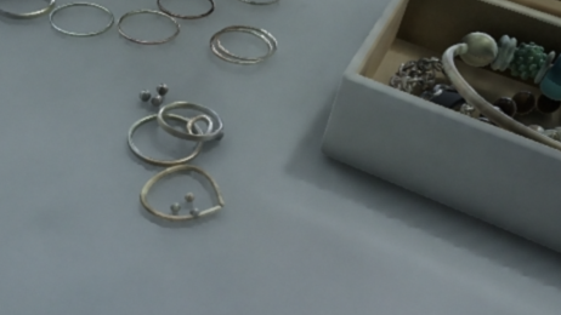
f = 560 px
- viewer distance to the metal jewelry at pixel x=191, y=126: 5.6 inches
- the silver beaded bangle at pixel x=474, y=50 depth from viewpoint: 6.5 inches
- farther of point x=290, y=101 and point x=85, y=195: Point x=290, y=101
- point x=519, y=36 camera distance: 6.9 inches
